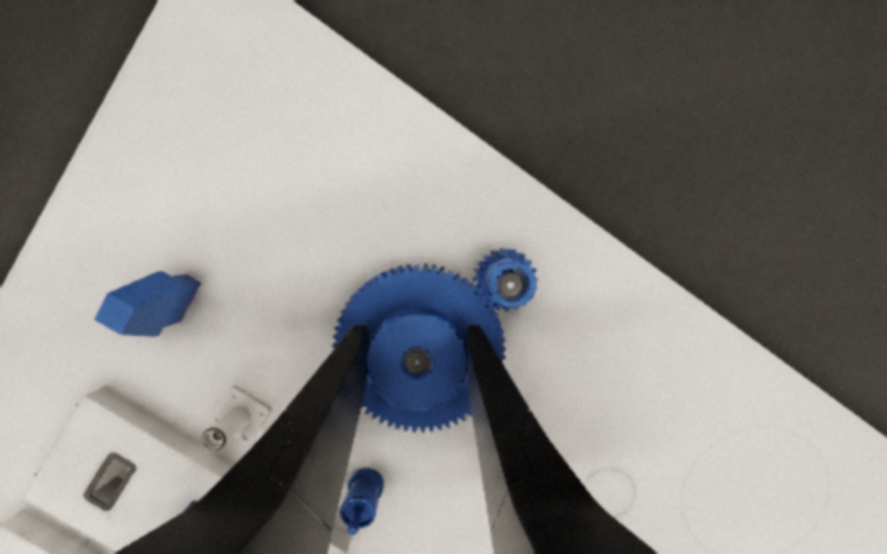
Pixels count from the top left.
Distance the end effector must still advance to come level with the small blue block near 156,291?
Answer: 0.005 m
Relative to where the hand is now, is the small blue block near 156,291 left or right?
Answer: left
